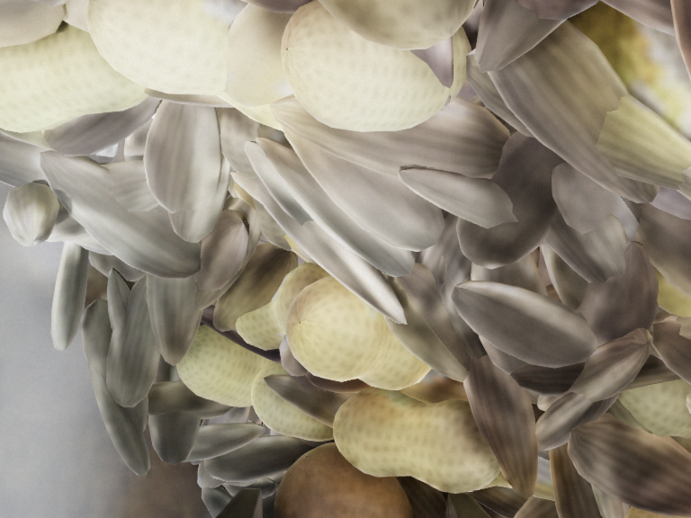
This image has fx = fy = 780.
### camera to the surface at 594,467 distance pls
0.086 metres.

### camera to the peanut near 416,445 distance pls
0.099 metres.

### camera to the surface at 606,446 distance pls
0.086 metres.

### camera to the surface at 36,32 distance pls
0.072 metres.

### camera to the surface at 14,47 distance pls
0.077 metres.

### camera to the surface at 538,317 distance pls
0.075 metres.

